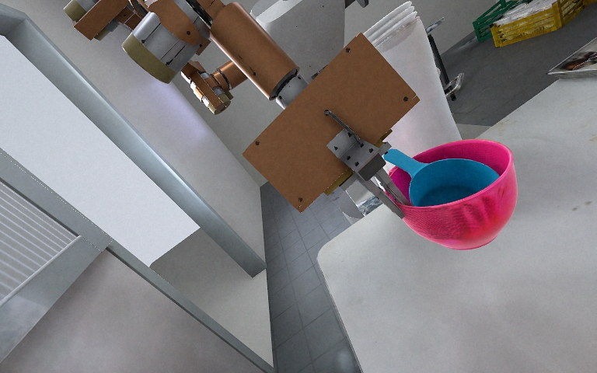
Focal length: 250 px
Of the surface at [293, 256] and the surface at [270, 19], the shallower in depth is the surface at [270, 19].
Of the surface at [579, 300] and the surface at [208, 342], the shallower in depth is the surface at [579, 300].
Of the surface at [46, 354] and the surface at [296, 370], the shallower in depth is the surface at [46, 354].
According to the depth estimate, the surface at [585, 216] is 13.9 in from the camera.
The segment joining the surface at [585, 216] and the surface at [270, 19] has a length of 34.5 in.
